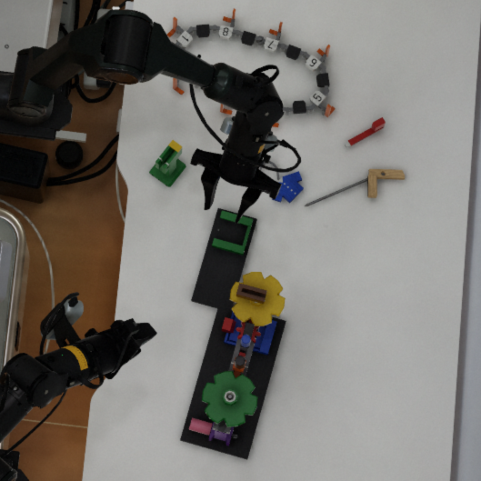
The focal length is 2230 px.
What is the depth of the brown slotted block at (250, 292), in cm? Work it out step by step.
Real size ≈ 4.7 cm
Opposite edges: (237, 289), (265, 297)
Apparent size = sqrt((265 - 237)^2 + (297 - 289)^2) = 29 px
Depth = focal length * real size / apparent size = 2230 * 4.7 / 29 = 361.4 cm
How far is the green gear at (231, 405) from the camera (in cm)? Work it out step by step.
Real size ≈ 8.8 cm
Opposite edges: (223, 371), (236, 426)
Apparent size = sqrt((236 - 223)^2 + (426 - 371)^2) = 57 px
Depth = focal length * real size / apparent size = 2230 * 8.8 / 57 = 344.3 cm
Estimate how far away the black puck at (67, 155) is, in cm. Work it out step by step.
Real size ≈ 5.7 cm
Opposite edges: (55, 155), (83, 155)
Apparent size = 83 - 55 = 28 px
Depth = focal length * real size / apparent size = 2230 * 5.7 / 28 = 454.0 cm
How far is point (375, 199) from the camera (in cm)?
373.9
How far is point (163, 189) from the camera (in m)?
3.743
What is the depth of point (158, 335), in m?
3.682
